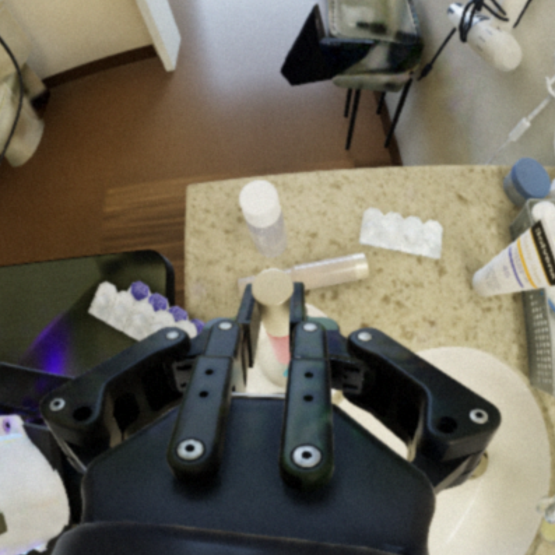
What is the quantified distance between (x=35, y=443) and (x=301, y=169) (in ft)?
4.171

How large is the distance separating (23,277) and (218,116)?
1262 mm

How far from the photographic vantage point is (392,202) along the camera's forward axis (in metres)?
0.388

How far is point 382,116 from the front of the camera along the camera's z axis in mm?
1339

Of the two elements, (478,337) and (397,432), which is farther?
(478,337)

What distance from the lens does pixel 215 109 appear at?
4.737 ft

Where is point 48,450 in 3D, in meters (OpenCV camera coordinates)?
(-0.262, 0.201, 0.300)

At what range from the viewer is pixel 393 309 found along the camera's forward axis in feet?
1.186

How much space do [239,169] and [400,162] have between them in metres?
0.648

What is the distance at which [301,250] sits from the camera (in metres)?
0.384

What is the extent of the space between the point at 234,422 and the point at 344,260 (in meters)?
0.284

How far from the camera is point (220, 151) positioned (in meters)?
1.389

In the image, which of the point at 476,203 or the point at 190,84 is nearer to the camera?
the point at 476,203

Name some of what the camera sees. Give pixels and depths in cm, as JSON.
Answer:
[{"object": "hair dryer", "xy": [484, 27], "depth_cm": 41.0}, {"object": "beige cosmetic tube", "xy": [329, 271], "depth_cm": 34.8}]

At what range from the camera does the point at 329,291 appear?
37.2 centimetres

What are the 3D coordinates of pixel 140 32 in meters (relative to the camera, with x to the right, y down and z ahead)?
(-0.750, -1.269, 1.397)

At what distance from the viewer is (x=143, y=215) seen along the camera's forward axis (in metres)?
1.352

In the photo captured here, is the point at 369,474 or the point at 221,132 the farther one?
the point at 221,132
